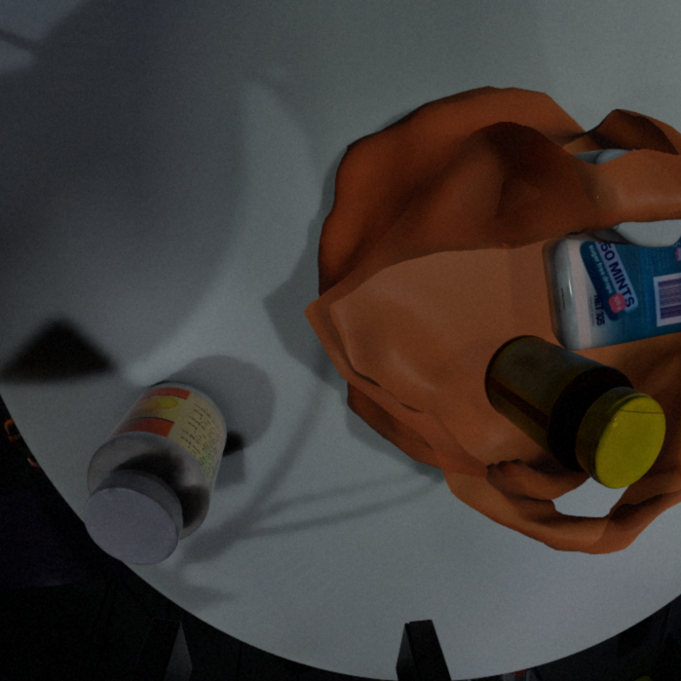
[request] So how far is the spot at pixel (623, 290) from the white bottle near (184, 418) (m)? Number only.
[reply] 0.224
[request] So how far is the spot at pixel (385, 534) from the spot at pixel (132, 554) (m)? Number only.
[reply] 0.172
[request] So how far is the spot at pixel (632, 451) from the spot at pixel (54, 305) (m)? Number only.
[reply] 0.291
